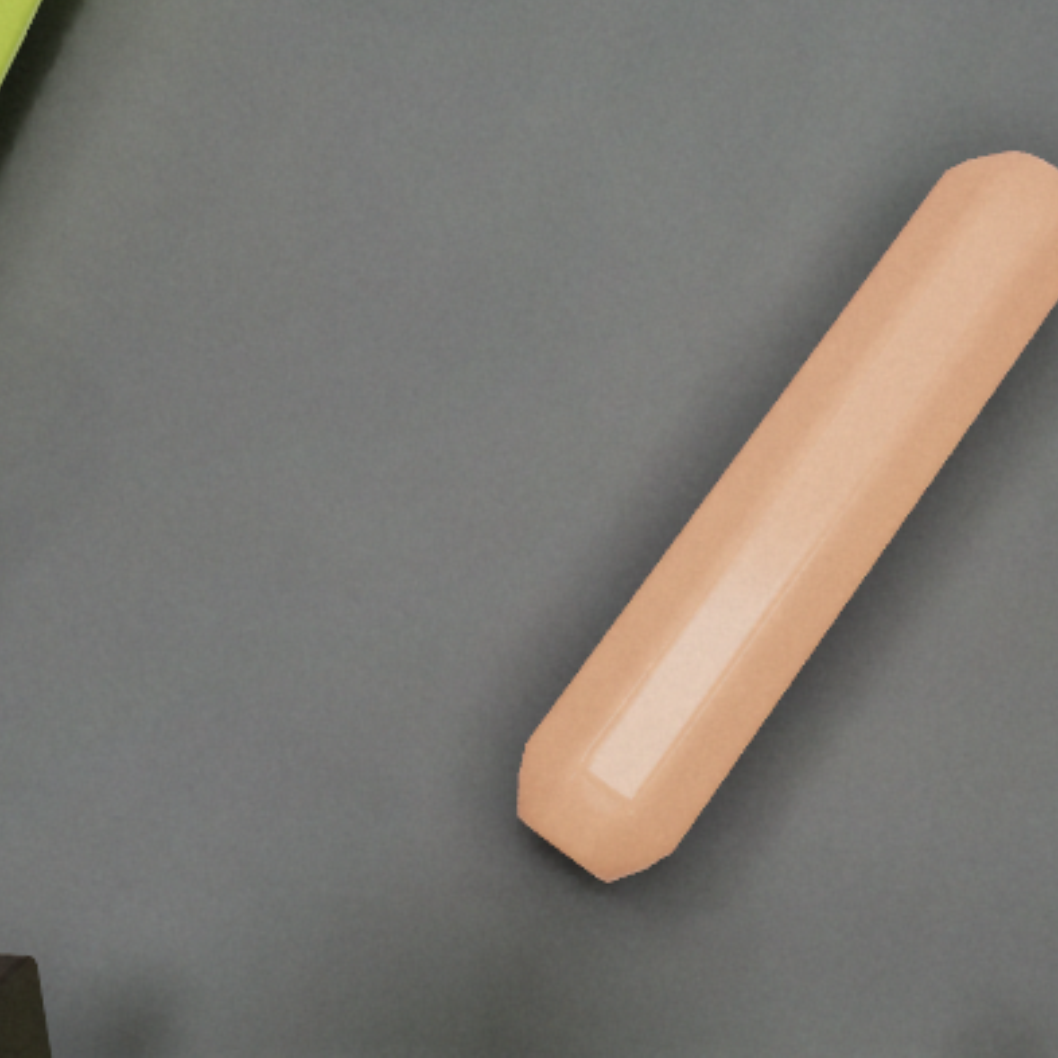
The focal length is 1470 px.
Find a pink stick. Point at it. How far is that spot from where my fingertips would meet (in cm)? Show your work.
Where the fingertips would meet: pixel (608, 1057), depth: about 10.8 cm
Pink stick: pixel (795, 467), depth: about 14.6 cm
Forward = object depth - fingertip depth = 14.6 - 10.8 = 3.8 cm
Right of the fingertips: about 1.8 cm
Down from the fingertips: about -4.5 cm
Distance = sqrt(forward^2 + right^2 + down^2) = sqrt(3.8^2 + 1.8^2 + (-4.5)^2) = 6.2 cm
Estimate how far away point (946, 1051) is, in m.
0.15
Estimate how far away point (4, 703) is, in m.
0.16
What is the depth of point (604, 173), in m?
0.17
